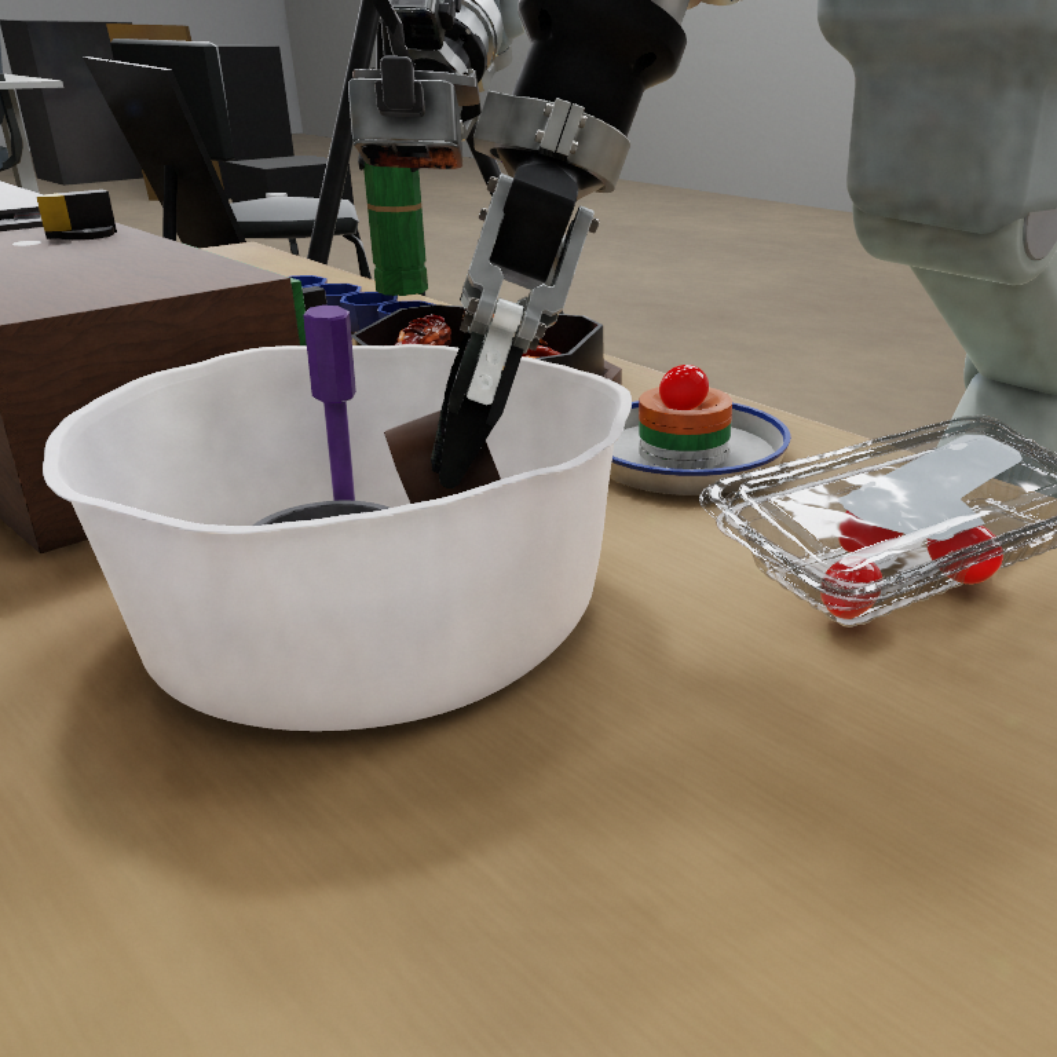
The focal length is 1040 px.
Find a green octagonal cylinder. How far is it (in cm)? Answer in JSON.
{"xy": [391, 189], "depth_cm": 78.4}
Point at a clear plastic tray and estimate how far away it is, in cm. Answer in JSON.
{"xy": [836, 509], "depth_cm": 47.0}
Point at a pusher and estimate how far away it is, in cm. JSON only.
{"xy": [340, 386], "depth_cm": 46.3}
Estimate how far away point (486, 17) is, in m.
0.92
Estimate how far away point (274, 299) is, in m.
0.55
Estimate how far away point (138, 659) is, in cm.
42.7
